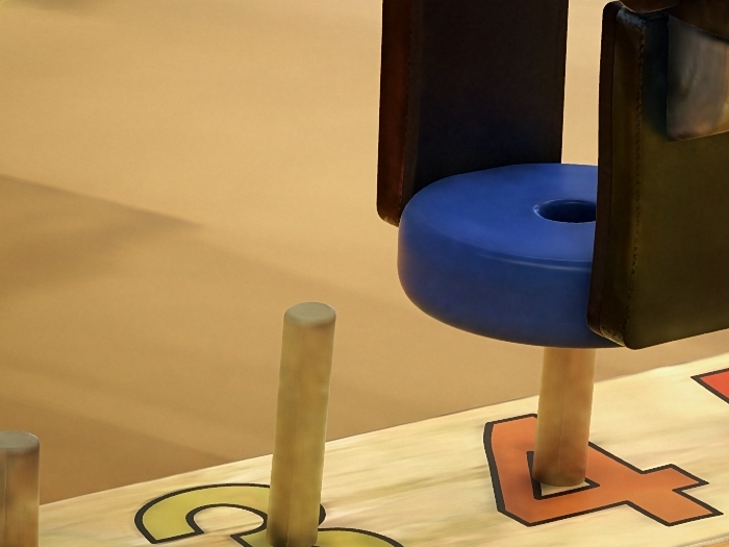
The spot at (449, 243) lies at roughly 55 centimetres from the camera.
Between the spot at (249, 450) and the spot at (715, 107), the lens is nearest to the spot at (715, 107).
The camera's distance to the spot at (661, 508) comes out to 64 centimetres.
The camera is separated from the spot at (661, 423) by 67 centimetres.
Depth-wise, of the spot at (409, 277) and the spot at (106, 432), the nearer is the spot at (409, 277).
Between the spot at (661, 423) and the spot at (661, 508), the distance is 3 centimetres.
